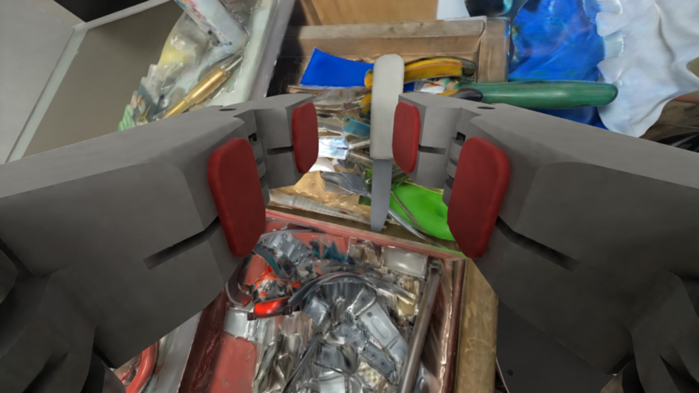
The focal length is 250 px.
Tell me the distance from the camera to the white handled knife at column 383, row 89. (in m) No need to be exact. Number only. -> 0.20
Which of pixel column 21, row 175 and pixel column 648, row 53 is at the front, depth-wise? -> pixel column 21, row 175
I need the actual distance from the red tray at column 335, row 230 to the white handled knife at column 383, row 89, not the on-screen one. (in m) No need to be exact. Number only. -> 0.12
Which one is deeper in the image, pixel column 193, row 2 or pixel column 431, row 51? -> pixel column 431, row 51
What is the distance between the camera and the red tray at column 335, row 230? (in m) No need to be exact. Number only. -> 0.21
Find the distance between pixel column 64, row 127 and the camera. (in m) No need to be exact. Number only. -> 0.29
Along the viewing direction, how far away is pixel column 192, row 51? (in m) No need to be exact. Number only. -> 0.23
